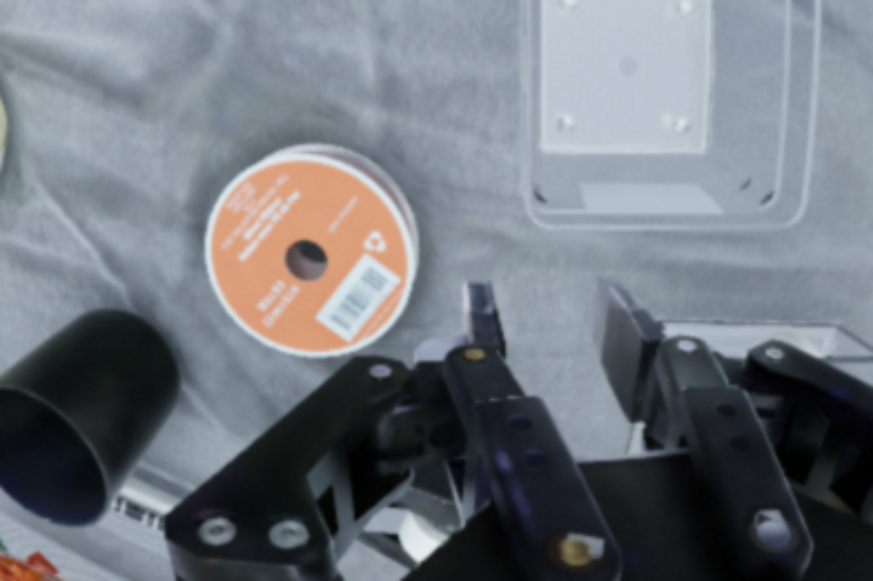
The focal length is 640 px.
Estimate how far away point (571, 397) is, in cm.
32.9
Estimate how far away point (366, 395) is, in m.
0.109
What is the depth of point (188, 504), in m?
0.079
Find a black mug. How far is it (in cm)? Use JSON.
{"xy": [65, 388], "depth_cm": 24.3}
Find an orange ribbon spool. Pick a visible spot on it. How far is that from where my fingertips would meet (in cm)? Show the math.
Where the fingertips would meet: at (544, 312), depth ≈ 16.8 cm
Orange ribbon spool: at (261, 266), depth ≈ 28.9 cm
Ahead = object depth - fingertip depth = 28.9 - 16.8 = 12.1 cm
Right of the fingertips ≈ -10.8 cm
Down from the fingertips ≈ -0.2 cm
Distance = √(ahead² + right² + down²) = √(12.1² + (-10.8)² + (-0.2)²) = 16.2 cm
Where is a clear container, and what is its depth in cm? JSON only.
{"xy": [660, 125], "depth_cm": 25.9}
